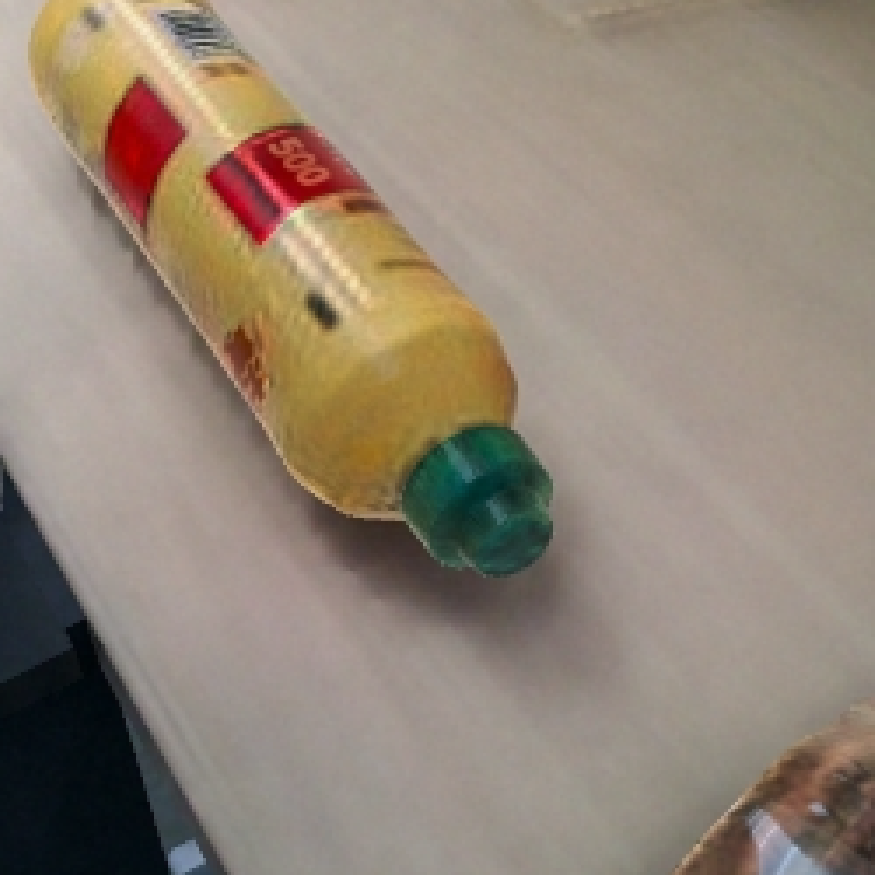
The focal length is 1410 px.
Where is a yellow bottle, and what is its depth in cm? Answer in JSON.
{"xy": [330, 383], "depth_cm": 31.4}
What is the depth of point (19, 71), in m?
0.493
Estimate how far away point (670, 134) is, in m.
0.438
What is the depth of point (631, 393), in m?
0.369
